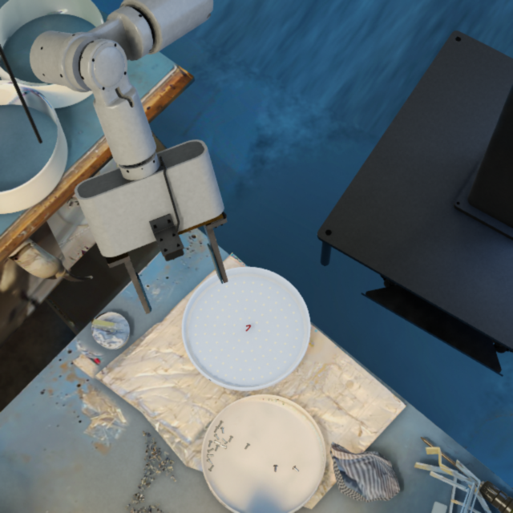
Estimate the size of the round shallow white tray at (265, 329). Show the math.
Physical size ~ 17.7 cm
Edge pixels: (182, 329), (310, 329)
Size in pixels = 310 - 182 = 128 px
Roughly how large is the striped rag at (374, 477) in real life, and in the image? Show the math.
Physical size ~ 8.7 cm
Edge pixels: (333, 468), (398, 482)
Size in pixels = sqrt((398 - 333)**2 + (482 - 468)**2) = 66 px
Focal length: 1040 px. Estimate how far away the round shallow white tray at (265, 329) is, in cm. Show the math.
Distance = focal length * physical size / size in pixels = 1040 * 17.7 / 128 = 143.8 cm
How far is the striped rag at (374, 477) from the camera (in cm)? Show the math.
Distance = focal length * physical size / size in pixels = 1040 * 8.7 / 66 = 137.1 cm
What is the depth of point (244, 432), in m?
1.394
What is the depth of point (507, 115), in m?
1.732
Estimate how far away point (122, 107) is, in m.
1.153
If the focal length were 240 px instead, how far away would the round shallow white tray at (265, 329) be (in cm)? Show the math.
Distance = focal length * physical size / size in pixels = 240 * 17.7 / 128 = 33.2 cm
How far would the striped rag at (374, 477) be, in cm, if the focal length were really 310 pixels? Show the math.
Distance = focal length * physical size / size in pixels = 310 * 8.7 / 66 = 40.9 cm
